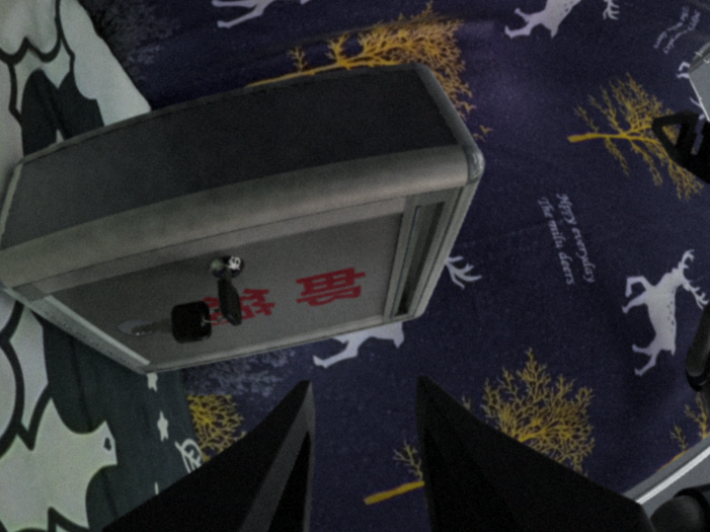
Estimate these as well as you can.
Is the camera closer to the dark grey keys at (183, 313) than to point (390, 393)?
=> yes
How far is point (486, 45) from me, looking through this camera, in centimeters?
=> about 61.6 cm
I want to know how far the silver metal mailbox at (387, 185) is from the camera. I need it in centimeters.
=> about 18.6 cm
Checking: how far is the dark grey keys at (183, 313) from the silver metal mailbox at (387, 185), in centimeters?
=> about 12.5 cm
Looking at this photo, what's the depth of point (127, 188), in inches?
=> about 7.0 in
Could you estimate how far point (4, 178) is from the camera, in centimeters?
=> about 18.8 cm
